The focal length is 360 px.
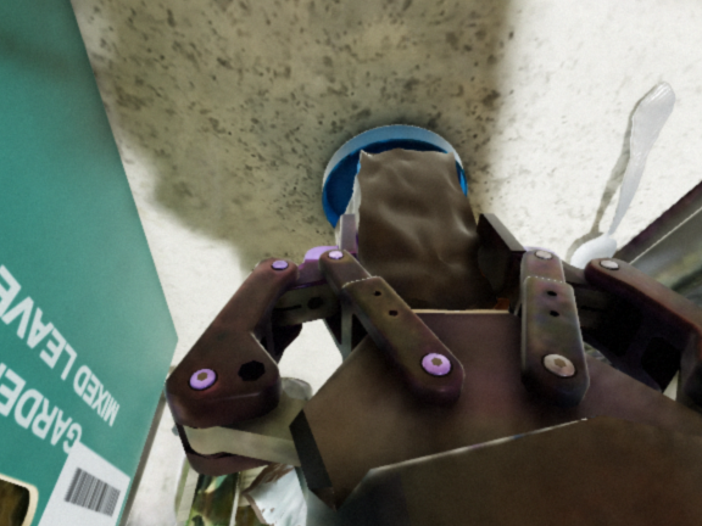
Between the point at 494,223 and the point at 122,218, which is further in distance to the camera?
the point at 122,218

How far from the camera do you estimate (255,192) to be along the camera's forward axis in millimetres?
257

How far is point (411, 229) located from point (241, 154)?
133 millimetres

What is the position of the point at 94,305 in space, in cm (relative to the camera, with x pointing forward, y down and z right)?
(22.7, 2.6, -16.1)

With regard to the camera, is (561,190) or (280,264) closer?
(280,264)

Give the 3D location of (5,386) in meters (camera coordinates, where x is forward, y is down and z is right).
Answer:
(0.161, 0.055, -0.153)

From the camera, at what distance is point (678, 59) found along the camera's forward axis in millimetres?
188

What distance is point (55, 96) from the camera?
0.166m

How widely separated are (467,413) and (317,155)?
194 mm

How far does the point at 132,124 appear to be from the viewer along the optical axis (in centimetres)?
21.7

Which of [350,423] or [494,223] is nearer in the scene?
[350,423]

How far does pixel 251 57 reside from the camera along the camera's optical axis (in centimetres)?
18.7

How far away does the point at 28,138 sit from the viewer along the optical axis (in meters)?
0.153

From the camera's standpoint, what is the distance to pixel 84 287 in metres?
0.213

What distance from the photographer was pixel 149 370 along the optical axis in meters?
0.342

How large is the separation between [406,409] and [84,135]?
217 mm

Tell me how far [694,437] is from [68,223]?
0.242 m
